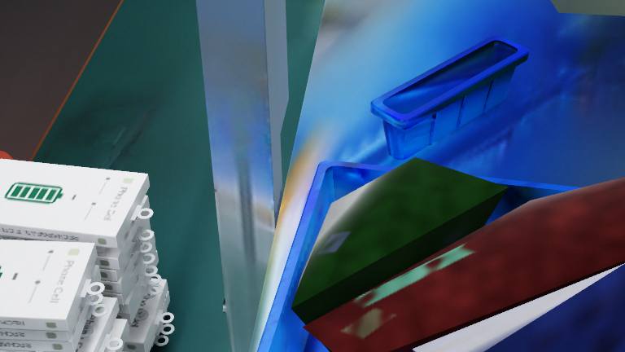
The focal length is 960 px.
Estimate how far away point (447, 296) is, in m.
0.48
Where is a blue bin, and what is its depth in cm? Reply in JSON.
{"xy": [486, 84], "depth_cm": 71.6}
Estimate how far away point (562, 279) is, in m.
0.48
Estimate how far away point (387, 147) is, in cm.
69.7
